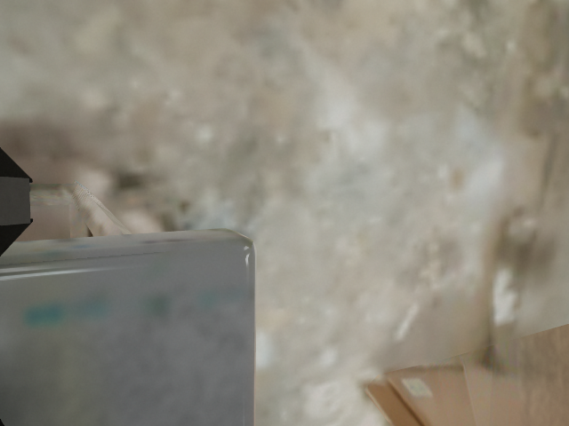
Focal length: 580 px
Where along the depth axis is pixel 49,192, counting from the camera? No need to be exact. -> 79 cm
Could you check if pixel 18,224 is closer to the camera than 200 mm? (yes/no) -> yes
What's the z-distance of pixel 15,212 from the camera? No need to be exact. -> 15 cm
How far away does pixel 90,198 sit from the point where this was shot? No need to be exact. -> 65 cm
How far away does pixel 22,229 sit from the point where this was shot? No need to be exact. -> 15 cm
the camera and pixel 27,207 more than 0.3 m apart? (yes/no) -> no
